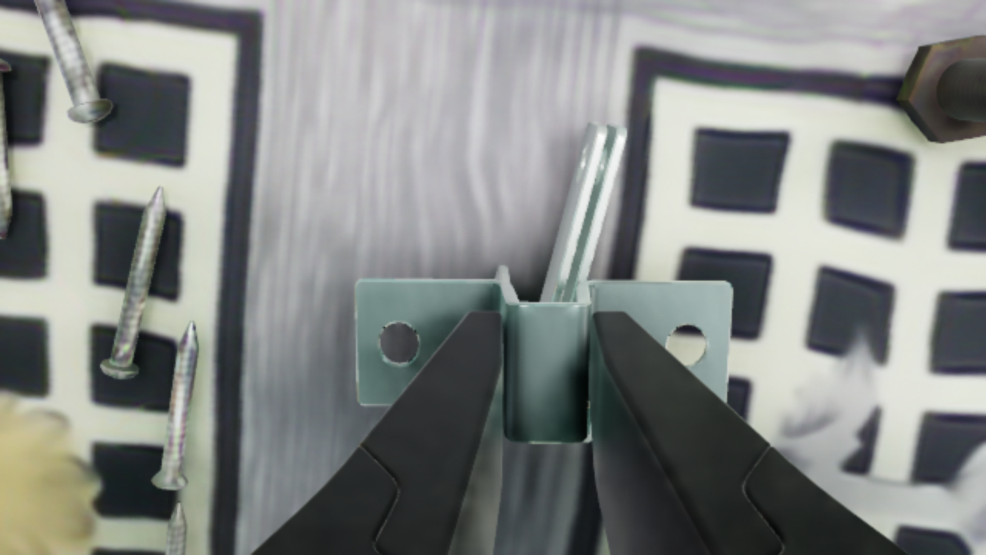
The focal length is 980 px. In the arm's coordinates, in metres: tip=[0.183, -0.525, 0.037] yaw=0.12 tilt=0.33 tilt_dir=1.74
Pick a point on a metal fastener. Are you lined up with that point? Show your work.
Metal fastener: at (63, 50)
Going straight down, the gripper lands at: (529, 294)
Gap right in the image ≈ -0.066 m
Gap up in the image ≈ 0.037 m
Image right, in the arm's axes = (cos(yaw), sin(yaw)) = (cos(0.12), sin(0.12)) = (0.993, 0.120)
Image up, in the arm's axes = (-sin(yaw), cos(yaw)) = (-0.120, 0.993)
Move = gap right × image right + gap up × image up = -0.066 × (0.993, 0.120) + 0.037 × (-0.120, 0.993) = (-0.070, 0.029) m
New position = tip + move = (0.183, -0.525) + (-0.070, 0.029) = (0.113, -0.496) m
Length of the move = √((-0.070)² + 0.029²) = 0.076 m
Lined up (within 0.02 m)? 0.076 ≥ 0.02, so no
